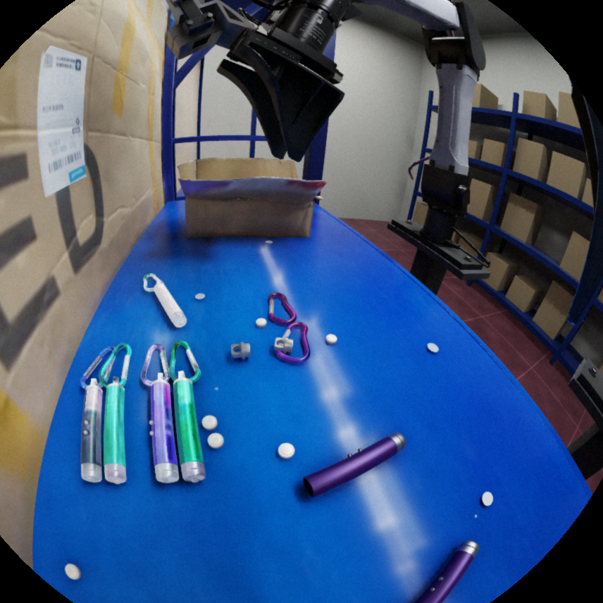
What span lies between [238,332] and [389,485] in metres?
0.157

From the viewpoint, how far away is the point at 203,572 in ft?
0.196

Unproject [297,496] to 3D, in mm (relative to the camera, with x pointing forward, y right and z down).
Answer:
(103, 0, 100)

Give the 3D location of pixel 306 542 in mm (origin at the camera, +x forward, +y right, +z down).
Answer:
(81, 5, 115)

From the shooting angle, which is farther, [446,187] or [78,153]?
[446,187]

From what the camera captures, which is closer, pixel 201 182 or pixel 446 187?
pixel 201 182

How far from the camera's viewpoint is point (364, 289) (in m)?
0.283

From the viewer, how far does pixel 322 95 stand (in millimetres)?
175

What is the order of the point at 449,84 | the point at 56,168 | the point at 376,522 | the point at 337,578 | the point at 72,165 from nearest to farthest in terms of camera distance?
the point at 337,578 < the point at 376,522 < the point at 56,168 < the point at 72,165 < the point at 449,84

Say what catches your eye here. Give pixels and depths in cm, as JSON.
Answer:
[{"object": "white mini flashlight", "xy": [172, 305], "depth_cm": 19.7}, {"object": "dark grey mini flashlight", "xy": [89, 428], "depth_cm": 9.4}, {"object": "green mini flashlight", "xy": [116, 435], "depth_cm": 9.8}, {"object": "brown cardboard box", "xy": [210, 206], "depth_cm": 33.6}, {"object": "purple mini flashlight", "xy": [340, 469], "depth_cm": 10.6}]

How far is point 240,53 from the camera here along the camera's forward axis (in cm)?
12.2

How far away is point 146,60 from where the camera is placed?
227 millimetres

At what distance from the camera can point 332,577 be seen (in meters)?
0.066

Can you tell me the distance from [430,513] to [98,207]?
39.5 cm

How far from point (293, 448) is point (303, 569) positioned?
69 mm

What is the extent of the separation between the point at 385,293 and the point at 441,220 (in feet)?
0.775

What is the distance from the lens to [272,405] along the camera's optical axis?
0.489ft

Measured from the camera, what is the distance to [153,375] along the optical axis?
151 mm
